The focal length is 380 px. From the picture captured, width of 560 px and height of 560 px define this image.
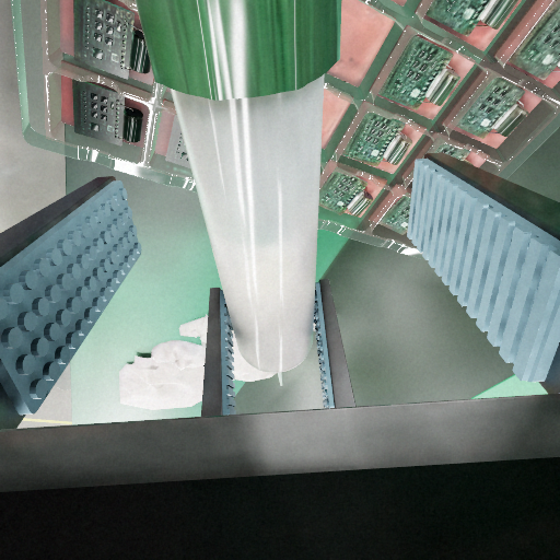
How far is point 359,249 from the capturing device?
0.52 meters

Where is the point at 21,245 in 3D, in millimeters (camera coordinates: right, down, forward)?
(-43, -6, 64)

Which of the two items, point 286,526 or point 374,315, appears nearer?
point 286,526

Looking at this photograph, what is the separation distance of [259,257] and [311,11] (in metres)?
0.07

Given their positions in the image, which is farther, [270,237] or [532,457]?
[270,237]

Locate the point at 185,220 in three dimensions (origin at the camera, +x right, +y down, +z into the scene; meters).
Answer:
(-0.115, -0.072, 0.465)

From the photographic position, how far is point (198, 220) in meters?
0.47

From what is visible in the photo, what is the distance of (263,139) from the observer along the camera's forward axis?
10.1 cm

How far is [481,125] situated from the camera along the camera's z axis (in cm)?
37.8

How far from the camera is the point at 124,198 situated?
0.10m

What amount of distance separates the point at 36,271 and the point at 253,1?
6.5 centimetres

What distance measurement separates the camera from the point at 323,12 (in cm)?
8.5

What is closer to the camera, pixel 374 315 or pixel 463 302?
pixel 463 302

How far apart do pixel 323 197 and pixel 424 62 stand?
160 millimetres

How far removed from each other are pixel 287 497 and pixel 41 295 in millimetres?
60

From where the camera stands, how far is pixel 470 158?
0.41 meters

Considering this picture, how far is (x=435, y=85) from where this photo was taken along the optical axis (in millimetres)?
341
